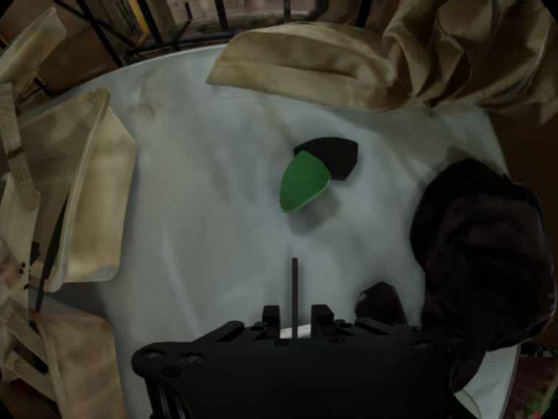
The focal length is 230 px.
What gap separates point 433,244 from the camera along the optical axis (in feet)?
0.56

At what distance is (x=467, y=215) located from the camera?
6.22 inches

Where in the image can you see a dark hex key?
(294, 306)

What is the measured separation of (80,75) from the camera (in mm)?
303

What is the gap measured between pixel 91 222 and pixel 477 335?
0.34 m

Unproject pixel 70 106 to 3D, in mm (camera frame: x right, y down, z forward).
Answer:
(-221, -110, 157)

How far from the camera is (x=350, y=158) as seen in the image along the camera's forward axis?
204mm

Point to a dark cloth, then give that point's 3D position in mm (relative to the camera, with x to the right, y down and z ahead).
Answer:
[465, 256], at (154, 39, 146)

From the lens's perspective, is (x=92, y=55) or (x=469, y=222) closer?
(x=469, y=222)

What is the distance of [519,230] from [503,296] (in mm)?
64

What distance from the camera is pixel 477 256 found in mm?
138

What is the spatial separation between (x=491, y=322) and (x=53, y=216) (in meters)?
0.50

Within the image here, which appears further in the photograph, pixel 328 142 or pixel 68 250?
pixel 328 142

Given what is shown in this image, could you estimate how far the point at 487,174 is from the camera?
0.18 meters

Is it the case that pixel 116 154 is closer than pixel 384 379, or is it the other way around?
pixel 384 379

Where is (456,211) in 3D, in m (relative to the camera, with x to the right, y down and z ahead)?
(0.157, 0.002, 0.163)

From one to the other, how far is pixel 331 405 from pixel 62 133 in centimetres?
35.4

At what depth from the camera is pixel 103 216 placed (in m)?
0.17

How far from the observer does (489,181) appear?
0.17 meters
